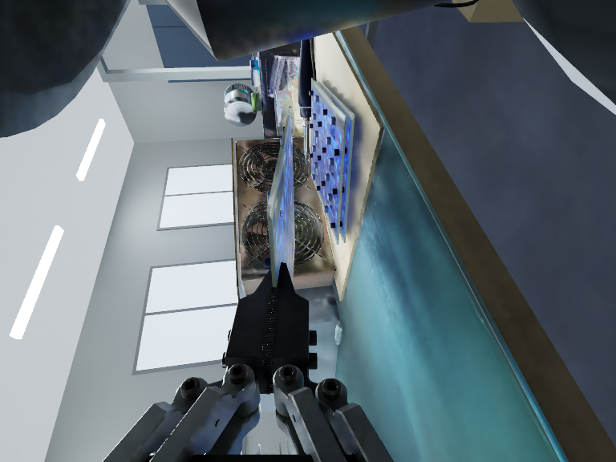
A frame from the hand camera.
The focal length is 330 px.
The photo places the surface at (456,356) at a depth of 16.4 cm.
The camera sees the circuit board panel seen at (276,234) at a depth of 13.5 cm.
Looking at the surface at (74,70) and the surface at (396,93), what sits nearer the lens is the surface at (74,70).
The estimated distance from the surface at (74,70) to the surface at (456,356) is 18.1 cm.
The depth at the surface at (505,298) is 14.8 cm.
Along the camera's viewing axis, the surface at (399,177) is 21.3 cm out.
